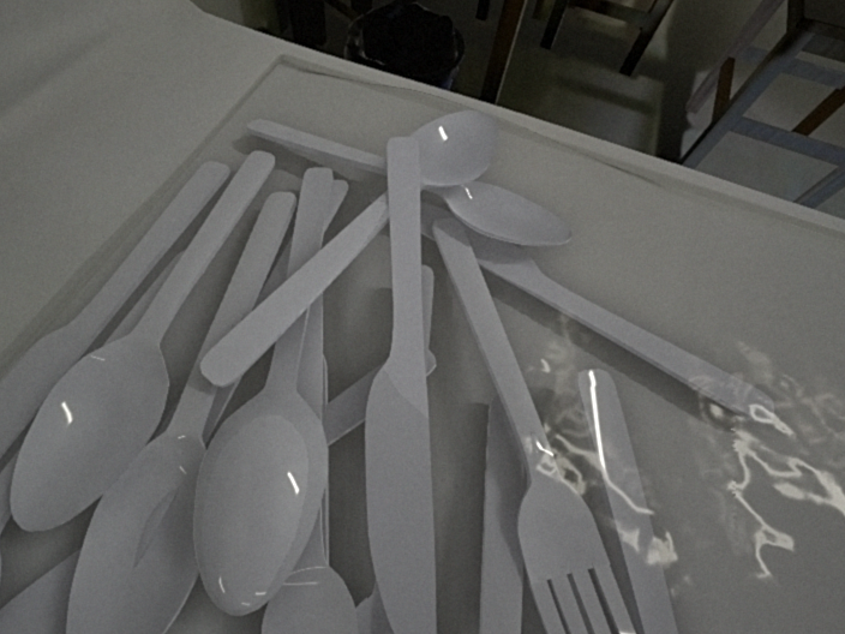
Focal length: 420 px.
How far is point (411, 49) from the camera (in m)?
1.140
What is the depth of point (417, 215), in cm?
14.6
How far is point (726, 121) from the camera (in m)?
1.014
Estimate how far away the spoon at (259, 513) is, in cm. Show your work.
True size ≈ 2.4 cm
Opposite edges: (205, 500), (298, 523)
Size in the image = √((298 − 205)² + (523 − 500)²) = 96 px
Depth = focal length × true size ÷ size in the image = 420 × 2.4 ÷ 96 = 10.5 cm
